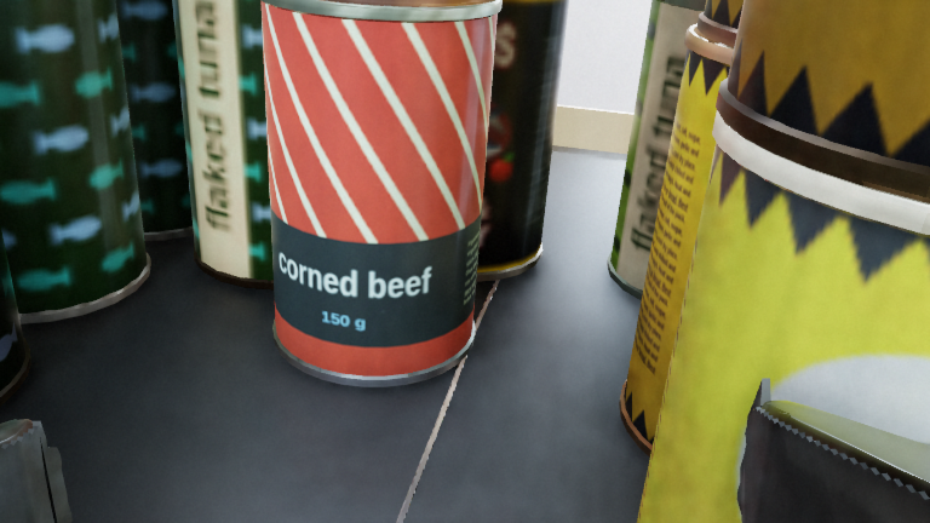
1. Pixel x=781, y=23 — left of the gripper or not? (Y/N)
N
2. Pixel x=689, y=466 — left of the gripper or not? (Y/N)
N
3. Pixel x=698, y=435 — left of the gripper or not? (Y/N)
N
4. Tool tip moves 1.4 inches along its heading. Still short of pixel x=781, y=23 afterwards? (Y/N)
N
